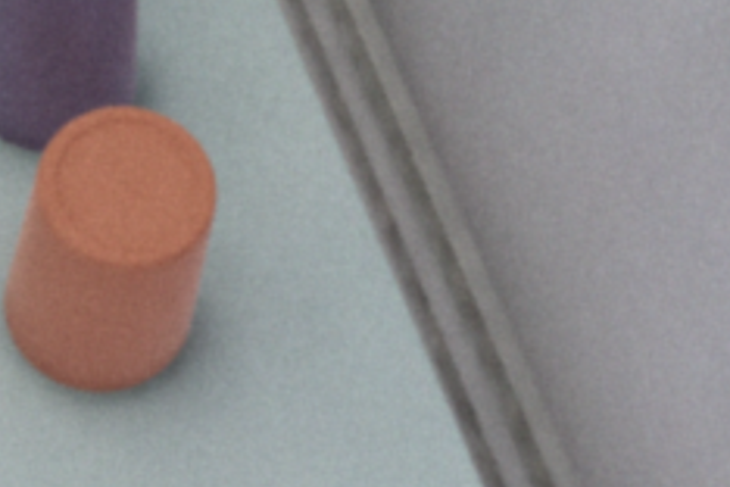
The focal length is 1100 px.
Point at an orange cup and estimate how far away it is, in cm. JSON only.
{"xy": [92, 198], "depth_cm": 39.4}
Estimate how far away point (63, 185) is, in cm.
39.3
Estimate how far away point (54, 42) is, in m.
0.462
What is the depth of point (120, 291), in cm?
40.4
